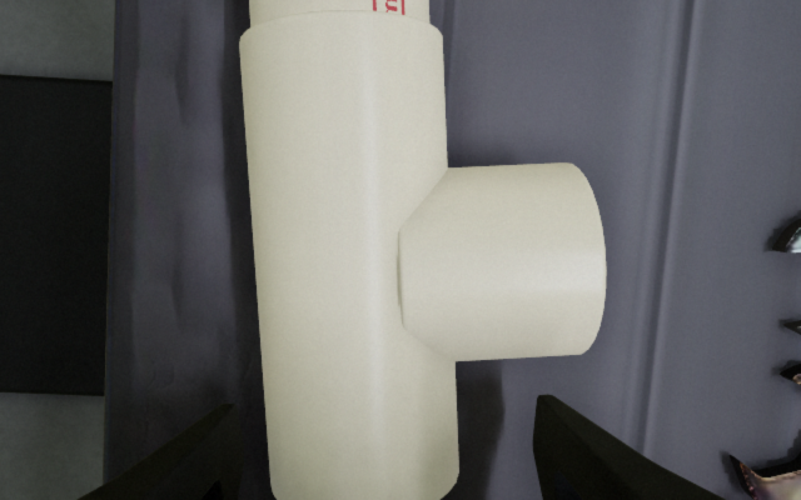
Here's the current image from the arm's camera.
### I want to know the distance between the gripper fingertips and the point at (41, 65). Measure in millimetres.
349 millimetres

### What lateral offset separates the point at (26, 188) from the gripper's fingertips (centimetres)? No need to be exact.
left by 22 centimetres

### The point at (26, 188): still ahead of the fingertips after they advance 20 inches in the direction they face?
no

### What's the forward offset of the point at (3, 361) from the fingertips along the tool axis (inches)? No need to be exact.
8 inches

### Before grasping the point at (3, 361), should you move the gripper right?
no

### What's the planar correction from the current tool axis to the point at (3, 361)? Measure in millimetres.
left by 243 millimetres / down by 128 millimetres

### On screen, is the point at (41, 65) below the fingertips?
no

